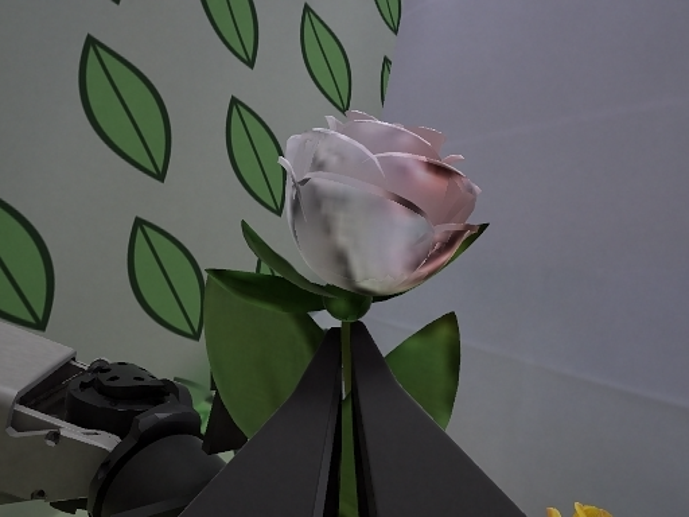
From where the picture was taken, pixel 288,307 is about 11.0cm away.
distance from the white rose at 368,191 to pixel 288,307 is roughly 4.3cm
Of pixel 390,128 and pixel 127,427, the camera is closer to pixel 390,128.
Judging by eye, the white rose at 368,191 is 8.0cm from the camera.
The depth at pixel 248,327 is 12.0cm.
From where the picture was taken, pixel 447,350 is about 9.5cm away.
Along the camera's viewing axis, pixel 376,350 is 8.9cm out.
